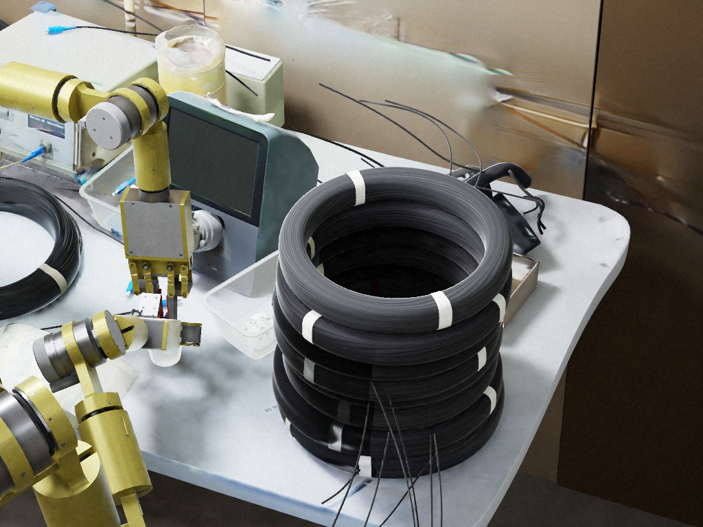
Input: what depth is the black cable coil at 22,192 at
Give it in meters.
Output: 3.14 m
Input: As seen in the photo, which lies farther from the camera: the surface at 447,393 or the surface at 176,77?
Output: the surface at 176,77
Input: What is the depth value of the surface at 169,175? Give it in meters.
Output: 2.73 m
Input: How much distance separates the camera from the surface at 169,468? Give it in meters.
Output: 2.77 m
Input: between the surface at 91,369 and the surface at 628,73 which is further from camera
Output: the surface at 628,73
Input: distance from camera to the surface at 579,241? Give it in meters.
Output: 3.11 m
